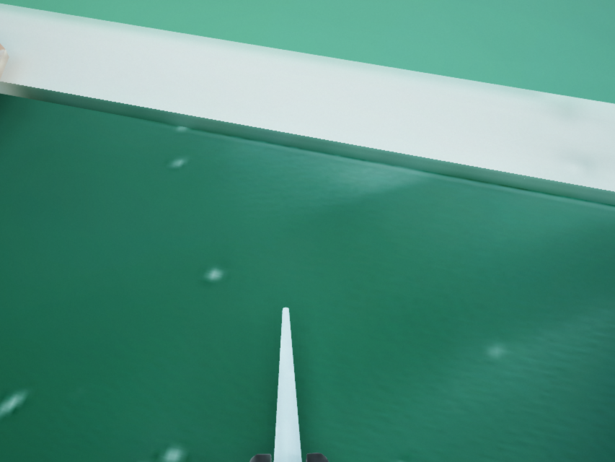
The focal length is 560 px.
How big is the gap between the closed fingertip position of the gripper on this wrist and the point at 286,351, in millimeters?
25

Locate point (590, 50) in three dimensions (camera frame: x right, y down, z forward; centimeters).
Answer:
(10.9, -6.9, 21.4)

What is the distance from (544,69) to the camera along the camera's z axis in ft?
0.675

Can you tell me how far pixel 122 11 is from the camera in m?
0.220

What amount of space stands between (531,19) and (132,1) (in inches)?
6.35

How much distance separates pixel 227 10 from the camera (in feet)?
0.730

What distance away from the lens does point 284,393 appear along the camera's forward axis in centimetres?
11.1

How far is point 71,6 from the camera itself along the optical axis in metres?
0.221

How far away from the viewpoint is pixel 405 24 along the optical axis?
0.723 feet

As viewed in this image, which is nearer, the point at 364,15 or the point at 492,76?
the point at 492,76

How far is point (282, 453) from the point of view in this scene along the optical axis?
103 millimetres

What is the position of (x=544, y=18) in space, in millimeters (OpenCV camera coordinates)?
(96, -86, 225)

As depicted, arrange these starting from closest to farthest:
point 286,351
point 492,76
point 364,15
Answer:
point 286,351 < point 492,76 < point 364,15

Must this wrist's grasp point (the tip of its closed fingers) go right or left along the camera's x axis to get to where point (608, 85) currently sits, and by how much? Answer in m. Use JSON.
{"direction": "right", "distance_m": 0.112}

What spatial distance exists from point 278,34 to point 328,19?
0.022 m

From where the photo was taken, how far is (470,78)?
0.201 meters

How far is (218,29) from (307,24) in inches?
1.37

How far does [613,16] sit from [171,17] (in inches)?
7.05

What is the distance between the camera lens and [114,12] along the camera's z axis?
219 millimetres

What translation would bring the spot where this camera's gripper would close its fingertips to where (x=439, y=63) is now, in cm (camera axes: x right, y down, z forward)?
(5.2, -10.7, 10.5)

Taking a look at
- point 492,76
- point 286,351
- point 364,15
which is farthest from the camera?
point 364,15

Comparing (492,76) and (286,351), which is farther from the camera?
(492,76)

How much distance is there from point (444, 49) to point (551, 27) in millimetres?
48

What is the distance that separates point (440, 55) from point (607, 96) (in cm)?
6.1

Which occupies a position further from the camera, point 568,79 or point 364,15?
point 364,15

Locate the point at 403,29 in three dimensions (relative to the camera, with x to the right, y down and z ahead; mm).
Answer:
(38, -79, 218)
